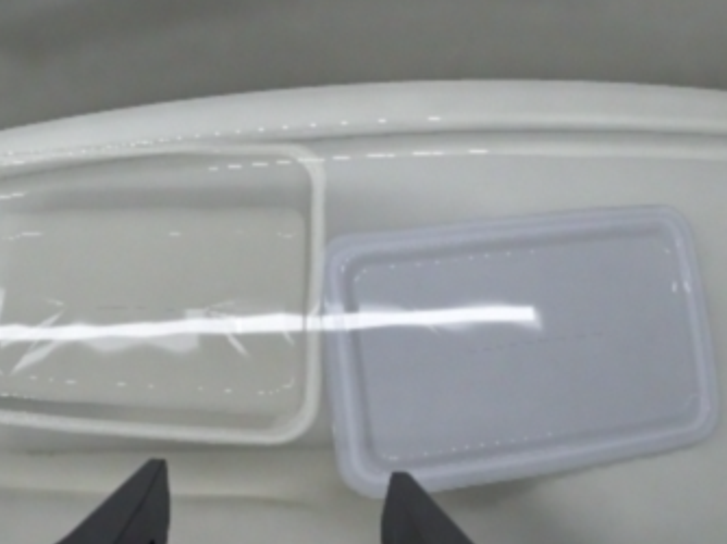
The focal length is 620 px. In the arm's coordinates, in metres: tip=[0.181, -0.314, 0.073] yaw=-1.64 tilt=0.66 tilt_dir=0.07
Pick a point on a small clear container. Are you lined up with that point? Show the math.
Small clear container: at (64, 242)
Where the gripper would land if lowered straight down: (309, 453)
Offset right in the picture ≈ -0.092 m
Offset up in the picture ≈ 0.069 m
Picture right, in the arm's axes = (cos(yaw), sin(yaw)) = (cos(-1.64), sin(-1.64)) = (-0.069, -0.998)
Picture up, in the arm's axes = (-sin(yaw), cos(yaw)) = (0.998, -0.069)
Move = offset right × picture right + offset up × picture up = -0.092 × (-0.069, -0.998) + 0.069 × (0.998, -0.069) = (0.075, 0.087) m
Goal = tip + move = (0.181, -0.314) + (0.075, 0.087) = (0.256, -0.227) m
Length of the move = √(0.075² + 0.087²) = 0.115 m
Lined up (within 0.02 m)? 0.115 ≥ 0.02, so no
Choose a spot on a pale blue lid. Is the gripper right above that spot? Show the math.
Pale blue lid: at (556, 405)
Where the gripper would land if lowered straight down: (309, 453)
Offset right in the picture ≈ 0.080 m
Offset up in the picture ≈ 0.019 m
Picture right, in the arm's axes = (cos(yaw), sin(yaw)) = (cos(-1.64), sin(-1.64)) = (-0.069, -0.998)
Picture up, in the arm's axes = (-sin(yaw), cos(yaw)) = (0.998, -0.069)
Move = offset right × picture right + offset up × picture up = 0.080 × (-0.069, -0.998) + 0.019 × (0.998, -0.069) = (0.013, -0.081) m
Goal = tip + move = (0.181, -0.314) + (0.013, -0.081) = (0.194, -0.395) m
Length of the move = √(0.013² + (-0.081)²) = 0.082 m
Lined up (within 0.02 m)? 0.082 ≥ 0.02, so no
